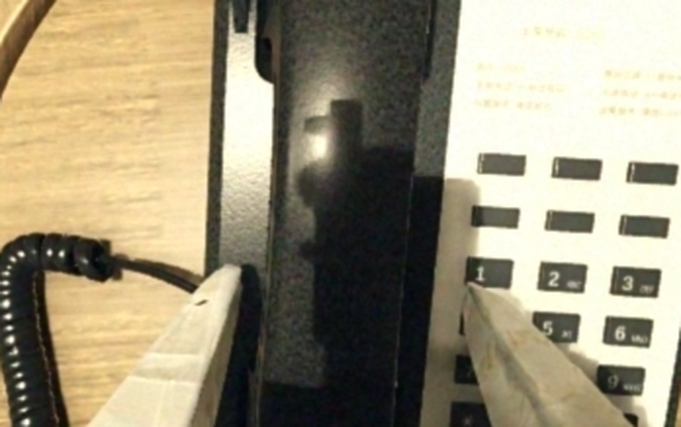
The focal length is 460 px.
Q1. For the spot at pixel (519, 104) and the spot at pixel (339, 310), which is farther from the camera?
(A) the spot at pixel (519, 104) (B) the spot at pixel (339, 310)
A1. (A) the spot at pixel (519, 104)

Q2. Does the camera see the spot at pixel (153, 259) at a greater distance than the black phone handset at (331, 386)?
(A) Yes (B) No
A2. (A) Yes

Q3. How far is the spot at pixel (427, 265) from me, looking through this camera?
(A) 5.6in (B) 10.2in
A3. (A) 5.6in

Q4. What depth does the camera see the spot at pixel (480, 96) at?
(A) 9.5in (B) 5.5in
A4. (B) 5.5in

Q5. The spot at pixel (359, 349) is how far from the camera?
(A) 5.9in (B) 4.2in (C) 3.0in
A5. (B) 4.2in

